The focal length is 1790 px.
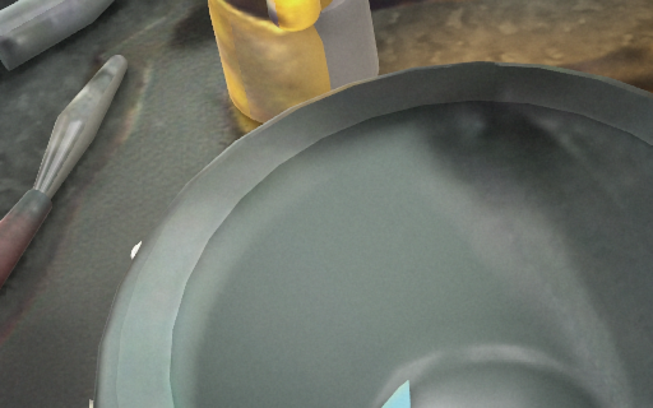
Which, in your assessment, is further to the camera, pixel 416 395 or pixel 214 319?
pixel 416 395

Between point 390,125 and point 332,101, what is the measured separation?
0.063ft

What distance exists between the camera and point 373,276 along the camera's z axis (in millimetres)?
552

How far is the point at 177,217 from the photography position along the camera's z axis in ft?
1.699

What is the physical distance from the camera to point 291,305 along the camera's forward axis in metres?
0.537

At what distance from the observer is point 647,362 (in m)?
0.532

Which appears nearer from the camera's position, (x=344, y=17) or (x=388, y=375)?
(x=388, y=375)

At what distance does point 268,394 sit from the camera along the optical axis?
52.4cm

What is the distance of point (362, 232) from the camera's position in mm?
547

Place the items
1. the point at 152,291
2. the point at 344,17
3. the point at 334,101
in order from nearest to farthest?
1. the point at 152,291
2. the point at 334,101
3. the point at 344,17

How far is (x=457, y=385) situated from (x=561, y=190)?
74mm

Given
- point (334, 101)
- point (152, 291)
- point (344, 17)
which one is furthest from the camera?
point (344, 17)

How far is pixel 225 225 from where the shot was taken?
0.516 meters

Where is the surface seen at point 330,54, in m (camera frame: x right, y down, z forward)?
(0.002, -0.053, 0.634)

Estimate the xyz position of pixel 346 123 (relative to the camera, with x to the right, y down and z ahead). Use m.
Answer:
(0.006, -0.024, 0.533)

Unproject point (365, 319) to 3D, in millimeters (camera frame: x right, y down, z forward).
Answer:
(12, 36, 554)

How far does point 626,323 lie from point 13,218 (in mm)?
230

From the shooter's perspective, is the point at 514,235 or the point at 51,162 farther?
the point at 51,162

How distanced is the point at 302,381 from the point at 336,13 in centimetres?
14.6

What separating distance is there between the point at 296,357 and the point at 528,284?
0.252ft

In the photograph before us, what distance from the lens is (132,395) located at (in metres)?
0.480

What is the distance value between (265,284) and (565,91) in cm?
10.6

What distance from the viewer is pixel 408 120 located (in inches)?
21.10
